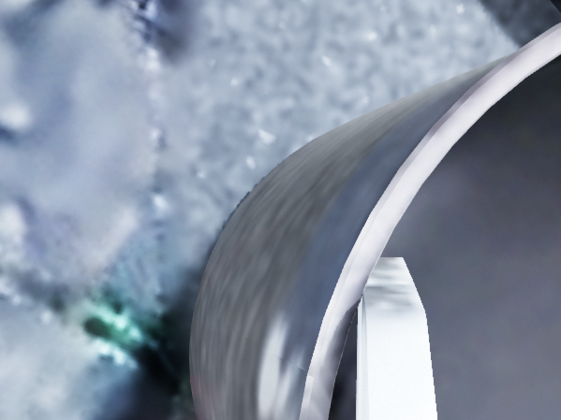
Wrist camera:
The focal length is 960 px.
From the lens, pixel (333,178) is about 21.9 cm away.
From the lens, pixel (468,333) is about 19.6 cm away.
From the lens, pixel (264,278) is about 22.8 cm away.
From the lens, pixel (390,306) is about 14.7 cm away.
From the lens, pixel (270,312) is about 20.7 cm away.
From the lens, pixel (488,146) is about 19.9 cm away.
